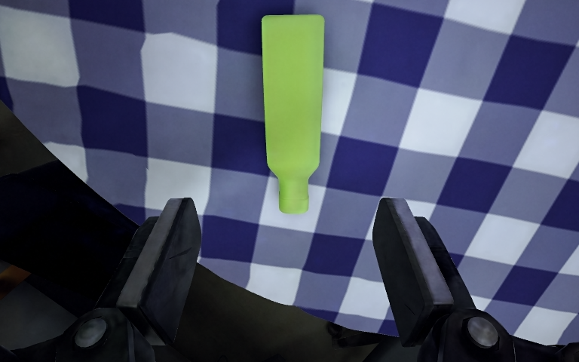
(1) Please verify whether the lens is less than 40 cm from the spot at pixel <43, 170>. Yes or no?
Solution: No
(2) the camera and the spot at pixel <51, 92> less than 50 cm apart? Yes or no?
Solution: Yes
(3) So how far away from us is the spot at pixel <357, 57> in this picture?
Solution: Roughly 18.3 cm
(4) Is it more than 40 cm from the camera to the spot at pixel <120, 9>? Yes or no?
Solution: No
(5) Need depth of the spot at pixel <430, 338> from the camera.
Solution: Roughly 6.2 cm
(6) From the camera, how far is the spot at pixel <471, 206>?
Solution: Roughly 22.7 cm
